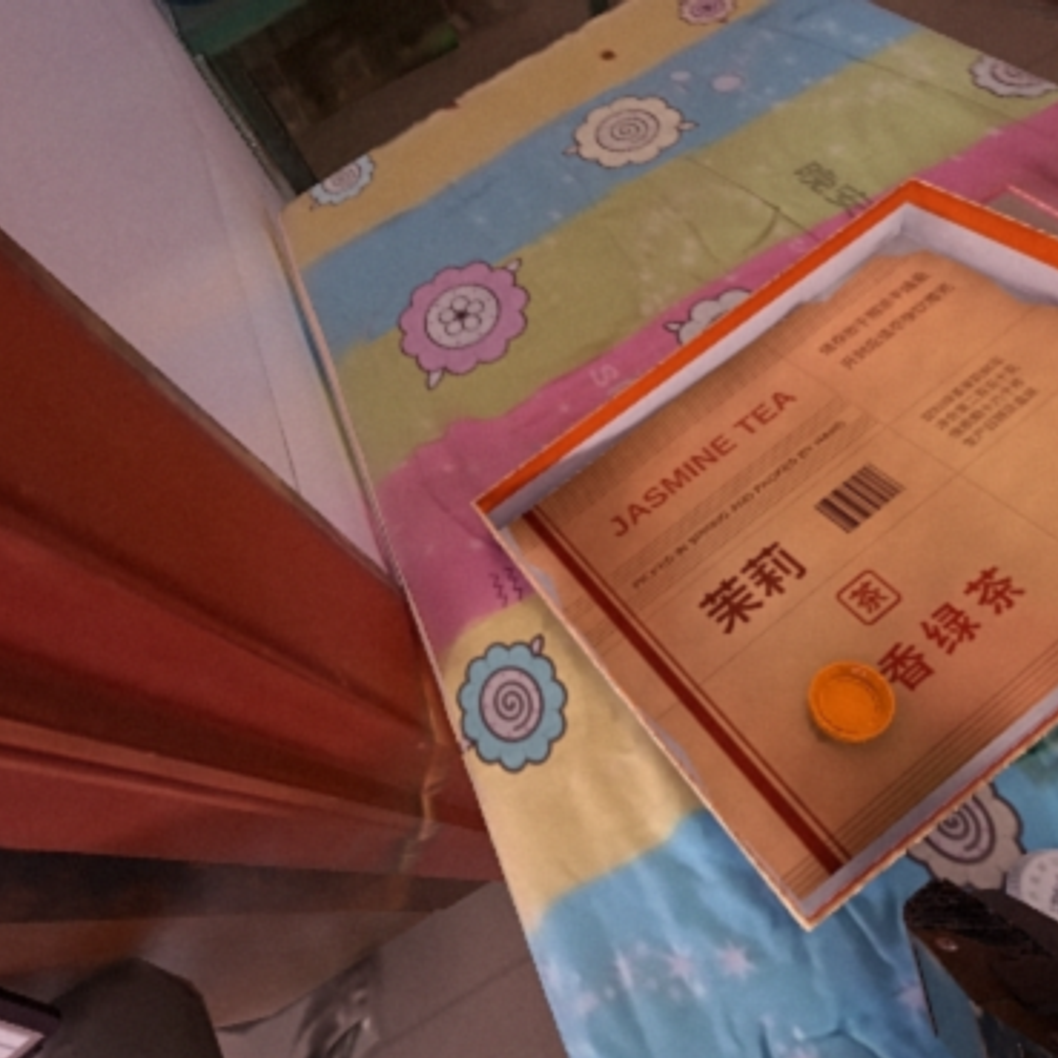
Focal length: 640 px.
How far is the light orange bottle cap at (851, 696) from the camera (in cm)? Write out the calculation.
Real span ~ 3.3 cm
Edge pixels: (851, 663), (851, 742)
Apparent span = 742 - 663 = 79 px
Depth = focal length * real span / apparent span = 640 * 3.3 / 79 = 26.7 cm
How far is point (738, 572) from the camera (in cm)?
30.6
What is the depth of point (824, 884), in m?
0.242
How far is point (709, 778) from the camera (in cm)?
26.8
